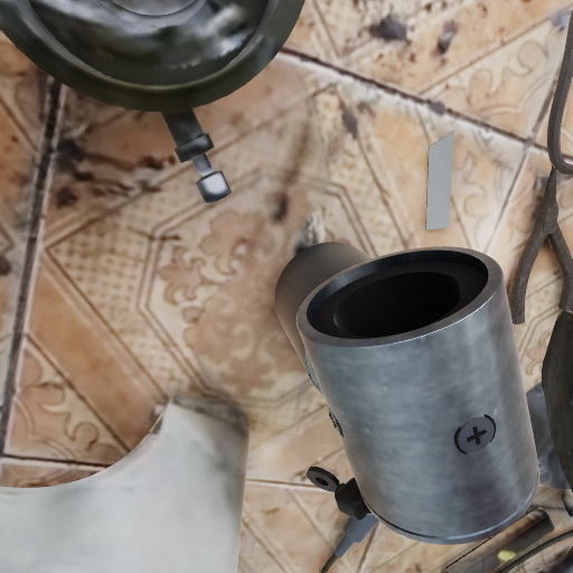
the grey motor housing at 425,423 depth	16.3 cm
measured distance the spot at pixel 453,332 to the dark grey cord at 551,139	20.2 cm
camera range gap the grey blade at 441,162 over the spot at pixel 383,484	12.2 cm
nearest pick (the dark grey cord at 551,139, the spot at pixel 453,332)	The spot at pixel 453,332
